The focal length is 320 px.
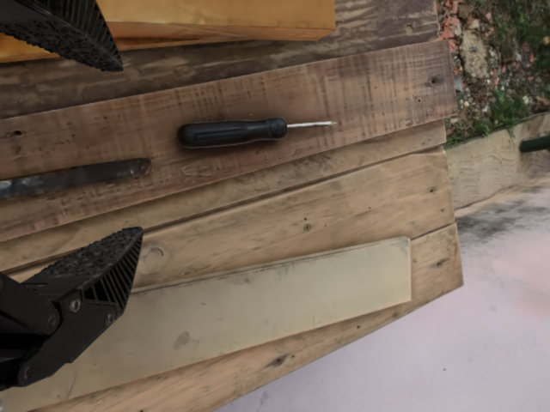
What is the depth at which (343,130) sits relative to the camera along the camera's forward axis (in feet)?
1.014

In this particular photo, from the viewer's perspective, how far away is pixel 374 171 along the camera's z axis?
350 mm

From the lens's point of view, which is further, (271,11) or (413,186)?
(413,186)

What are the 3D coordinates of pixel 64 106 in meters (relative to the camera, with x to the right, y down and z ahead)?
(-0.159, -0.076, 0.243)

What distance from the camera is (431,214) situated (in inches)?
15.25

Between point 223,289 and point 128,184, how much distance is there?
0.122 metres

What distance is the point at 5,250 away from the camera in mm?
242

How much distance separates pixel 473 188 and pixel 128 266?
5.750 ft

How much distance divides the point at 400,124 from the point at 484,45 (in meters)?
1.632

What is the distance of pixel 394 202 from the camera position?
1.198 feet

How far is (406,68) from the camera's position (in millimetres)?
327

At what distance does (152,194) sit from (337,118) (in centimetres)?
18.0

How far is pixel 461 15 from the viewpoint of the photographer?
146.6 cm

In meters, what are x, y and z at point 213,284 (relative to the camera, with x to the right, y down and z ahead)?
(-0.055, 0.071, 0.290)

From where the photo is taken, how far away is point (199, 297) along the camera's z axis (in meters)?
0.287

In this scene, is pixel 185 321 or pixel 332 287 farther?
pixel 332 287

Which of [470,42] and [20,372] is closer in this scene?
[20,372]

